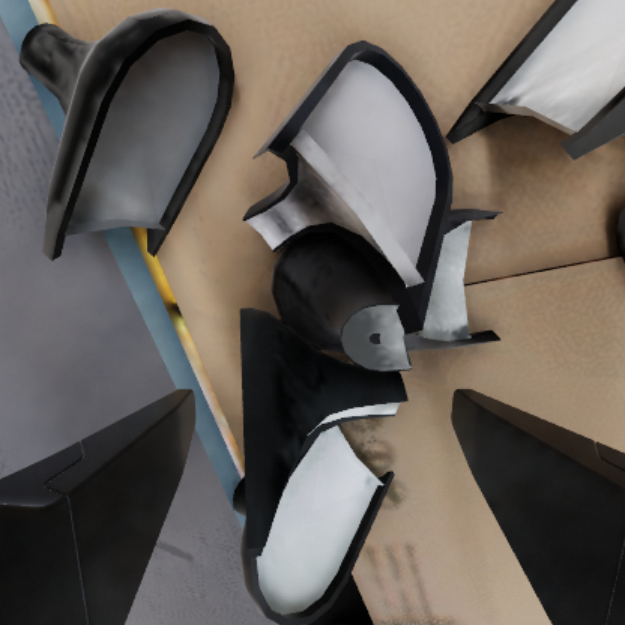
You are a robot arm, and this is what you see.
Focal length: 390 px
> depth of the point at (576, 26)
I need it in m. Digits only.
0.091
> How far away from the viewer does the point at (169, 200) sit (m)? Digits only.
0.119
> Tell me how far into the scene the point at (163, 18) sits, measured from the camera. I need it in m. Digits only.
0.074
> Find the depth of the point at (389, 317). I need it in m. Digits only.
0.079
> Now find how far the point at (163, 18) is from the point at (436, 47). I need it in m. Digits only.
0.069
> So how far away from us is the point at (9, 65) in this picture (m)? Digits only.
0.096
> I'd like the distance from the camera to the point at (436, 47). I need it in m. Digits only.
0.100
